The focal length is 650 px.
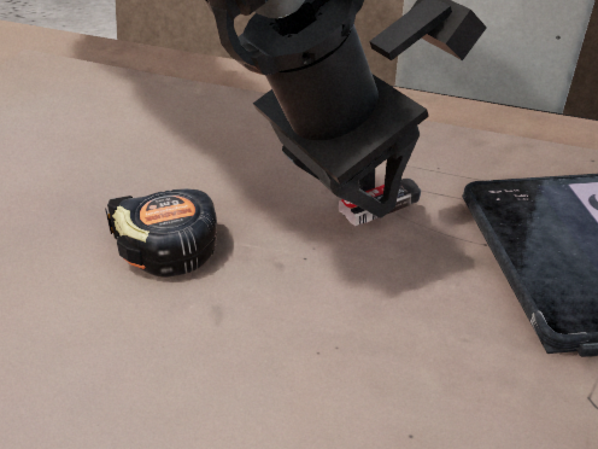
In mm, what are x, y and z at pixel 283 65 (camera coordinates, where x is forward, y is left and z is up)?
(343, 8, 83)

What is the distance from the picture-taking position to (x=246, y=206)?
51.0 centimetres

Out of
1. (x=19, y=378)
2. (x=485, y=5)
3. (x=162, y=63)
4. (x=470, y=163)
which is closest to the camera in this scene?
(x=19, y=378)

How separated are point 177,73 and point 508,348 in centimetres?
47.8

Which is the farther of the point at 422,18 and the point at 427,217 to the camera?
the point at 427,217

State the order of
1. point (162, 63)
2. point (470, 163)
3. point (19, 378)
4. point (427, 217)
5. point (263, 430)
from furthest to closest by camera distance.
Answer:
point (162, 63) → point (470, 163) → point (427, 217) → point (19, 378) → point (263, 430)

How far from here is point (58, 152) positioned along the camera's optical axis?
572 millimetres

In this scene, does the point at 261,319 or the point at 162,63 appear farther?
the point at 162,63

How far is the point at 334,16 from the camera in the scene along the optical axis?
0.343 metres

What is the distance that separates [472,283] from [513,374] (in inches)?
3.08

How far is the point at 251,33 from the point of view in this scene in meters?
0.362

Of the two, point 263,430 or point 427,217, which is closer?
point 263,430

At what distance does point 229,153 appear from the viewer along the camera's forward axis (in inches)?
22.50

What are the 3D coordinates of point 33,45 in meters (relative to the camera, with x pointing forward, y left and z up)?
(0.777, 0.318, 0.214)

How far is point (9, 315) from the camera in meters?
0.415

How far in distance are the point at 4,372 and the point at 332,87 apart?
251 mm

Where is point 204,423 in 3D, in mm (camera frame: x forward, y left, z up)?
(353, 51, -108)

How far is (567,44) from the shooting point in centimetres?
66.5

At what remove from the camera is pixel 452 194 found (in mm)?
524

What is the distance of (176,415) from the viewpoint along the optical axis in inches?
14.03

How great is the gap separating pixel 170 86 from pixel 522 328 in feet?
1.422

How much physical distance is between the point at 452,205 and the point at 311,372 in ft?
0.657

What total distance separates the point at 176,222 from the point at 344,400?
16.0cm
